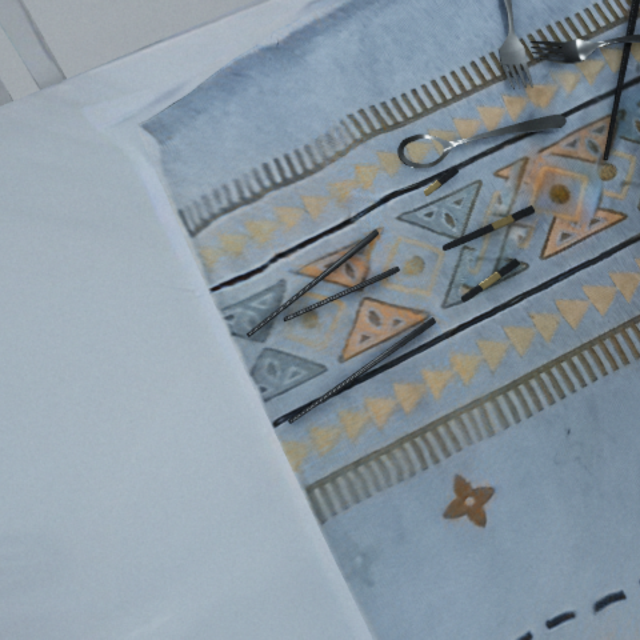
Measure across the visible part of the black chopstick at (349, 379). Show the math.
Actual span ≈ 15.1 cm
Edges: (289, 423), (434, 319)
Span in the image = √((434 - 289)² + (423 - 319)²) = 178 px
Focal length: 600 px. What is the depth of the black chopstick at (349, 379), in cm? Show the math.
Depth = focal length × actual span / span in the image = 600 × 15.1 / 178 = 50.9 cm
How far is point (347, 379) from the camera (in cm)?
50.3
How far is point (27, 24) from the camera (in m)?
0.616
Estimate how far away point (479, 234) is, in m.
0.525
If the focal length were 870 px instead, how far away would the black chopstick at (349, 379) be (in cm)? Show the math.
Depth = focal length × actual span / span in the image = 870 × 15.1 / 178 = 73.8 cm
